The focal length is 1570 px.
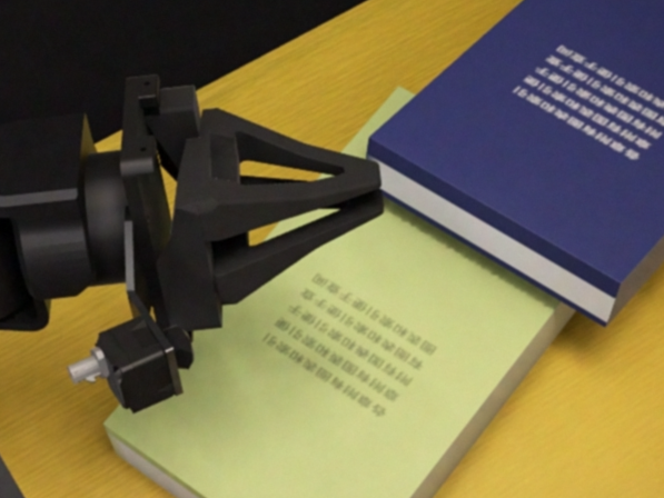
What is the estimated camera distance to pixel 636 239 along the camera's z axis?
0.801 m

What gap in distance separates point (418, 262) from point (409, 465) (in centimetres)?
11.7

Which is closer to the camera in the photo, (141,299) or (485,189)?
(141,299)

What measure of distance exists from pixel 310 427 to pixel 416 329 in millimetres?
78

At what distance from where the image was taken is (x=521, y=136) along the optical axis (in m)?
0.844

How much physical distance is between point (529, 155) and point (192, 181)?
0.256 m

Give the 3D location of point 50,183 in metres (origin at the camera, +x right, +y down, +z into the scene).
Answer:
(-0.113, -0.026, 0.631)

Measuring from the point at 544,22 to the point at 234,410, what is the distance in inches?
11.33

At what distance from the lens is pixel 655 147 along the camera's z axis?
33.27 inches

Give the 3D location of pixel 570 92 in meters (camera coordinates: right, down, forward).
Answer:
(0.130, -0.086, 0.868)

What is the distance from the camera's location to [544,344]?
853 mm

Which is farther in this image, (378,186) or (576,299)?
(576,299)

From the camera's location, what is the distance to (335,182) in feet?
2.146

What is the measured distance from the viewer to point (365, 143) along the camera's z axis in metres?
0.893

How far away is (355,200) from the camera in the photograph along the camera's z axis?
0.674m

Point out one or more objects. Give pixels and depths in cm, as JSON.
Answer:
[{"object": "dark blue book", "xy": [527, 150], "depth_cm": 83.7}]

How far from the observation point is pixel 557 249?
79.6 centimetres

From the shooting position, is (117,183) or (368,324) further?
(368,324)
